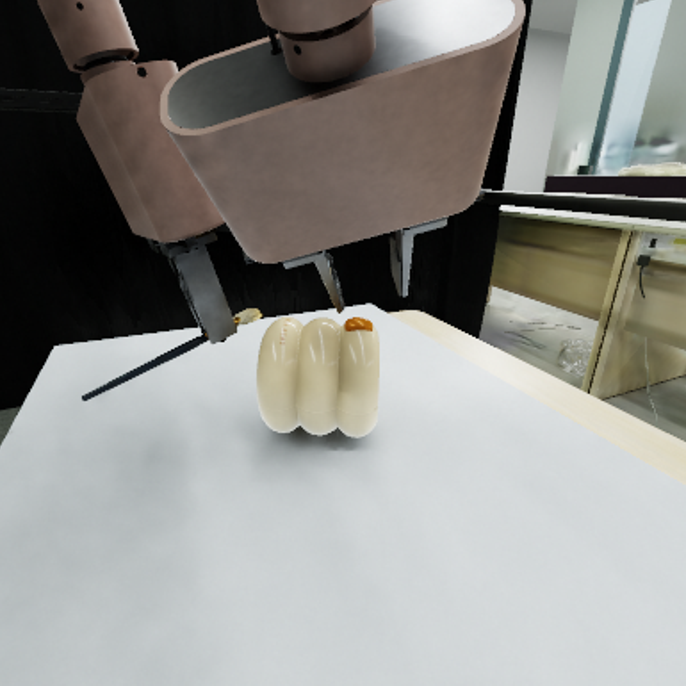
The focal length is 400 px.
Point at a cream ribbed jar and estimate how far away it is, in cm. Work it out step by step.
Location: (328, 380)
Edges: (257, 377), (379, 377)
Size in pixels = 379 − 257 = 122 px
Physical size ≈ 9.7 cm
Distance = focal length × physical size ÷ size in pixels = 400 × 9.7 ÷ 122 = 31.8 cm
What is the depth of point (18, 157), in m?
1.303
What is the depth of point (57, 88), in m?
1.250
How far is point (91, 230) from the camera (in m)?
1.432
